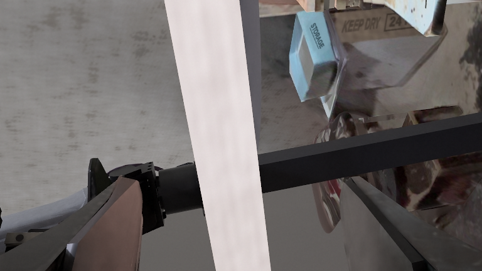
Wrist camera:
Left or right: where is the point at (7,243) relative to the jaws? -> left
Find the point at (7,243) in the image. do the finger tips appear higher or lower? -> higher
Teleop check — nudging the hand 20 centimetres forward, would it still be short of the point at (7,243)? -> nope
